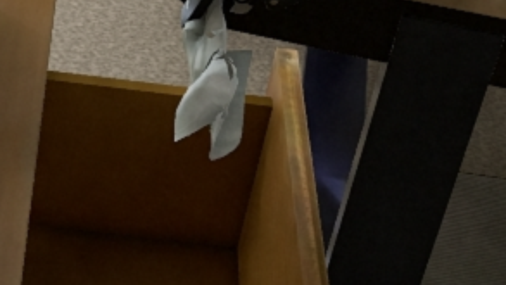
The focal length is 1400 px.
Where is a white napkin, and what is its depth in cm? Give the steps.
Location: (223, 116)
Edges: (190, 71), (248, 77)
Size in pixels = √((248 − 190)² + (77 − 71)²) = 58 px
Physical size ≈ 3.7 cm
Depth = focal length × physical size ÷ size in pixels = 1400 × 3.7 ÷ 58 = 89.3 cm
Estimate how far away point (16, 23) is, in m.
0.99
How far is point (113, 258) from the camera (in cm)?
113.2
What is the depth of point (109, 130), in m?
1.09
